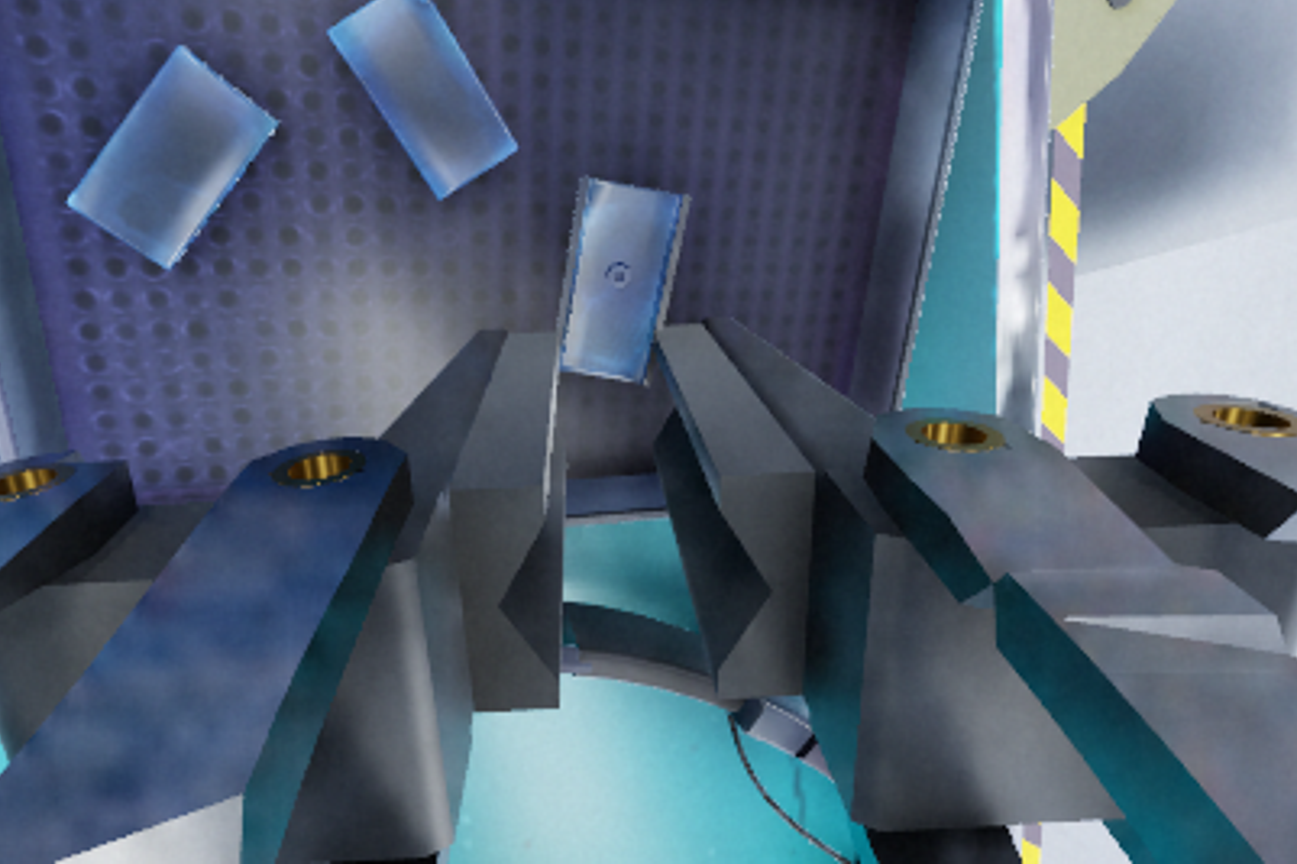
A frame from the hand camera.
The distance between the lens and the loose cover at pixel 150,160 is 10 centimetres.
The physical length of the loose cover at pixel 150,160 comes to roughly 3 centimetres.
